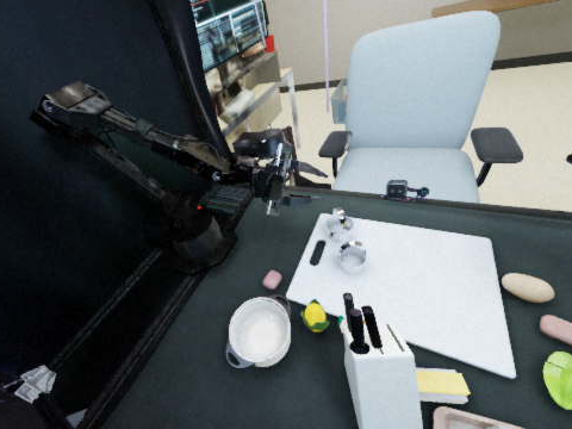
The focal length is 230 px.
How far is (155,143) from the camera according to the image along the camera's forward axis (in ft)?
1.372

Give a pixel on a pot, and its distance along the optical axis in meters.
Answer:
(257, 334), 0.468 meters

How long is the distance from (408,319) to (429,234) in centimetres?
22.3

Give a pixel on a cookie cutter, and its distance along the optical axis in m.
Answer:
(339,238), 0.593 m

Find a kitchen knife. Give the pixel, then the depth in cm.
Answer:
[371,328], 31.3 cm

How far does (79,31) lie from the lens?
1.397 ft

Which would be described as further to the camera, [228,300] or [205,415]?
[228,300]

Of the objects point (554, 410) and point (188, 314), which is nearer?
point (554, 410)

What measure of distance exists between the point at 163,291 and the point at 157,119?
0.469 meters

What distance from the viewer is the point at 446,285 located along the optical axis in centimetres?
49.7

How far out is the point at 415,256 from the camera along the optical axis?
1.806ft

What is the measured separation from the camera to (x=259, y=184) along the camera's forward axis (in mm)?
424

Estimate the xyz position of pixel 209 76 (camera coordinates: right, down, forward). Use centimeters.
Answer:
(-39.0, -67.6, 111.3)

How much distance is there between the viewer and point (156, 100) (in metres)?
0.597

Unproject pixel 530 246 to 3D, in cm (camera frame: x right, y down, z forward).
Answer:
(48.3, 6.4, 55.0)

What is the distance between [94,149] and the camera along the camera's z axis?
0.425 m

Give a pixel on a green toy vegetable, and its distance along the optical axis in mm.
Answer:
(561, 381), 365 mm

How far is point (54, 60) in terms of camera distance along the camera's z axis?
40.3cm

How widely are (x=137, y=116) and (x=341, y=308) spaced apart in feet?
2.211

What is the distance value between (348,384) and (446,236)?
0.383 m

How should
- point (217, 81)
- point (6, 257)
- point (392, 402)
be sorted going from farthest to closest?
point (217, 81) → point (6, 257) → point (392, 402)
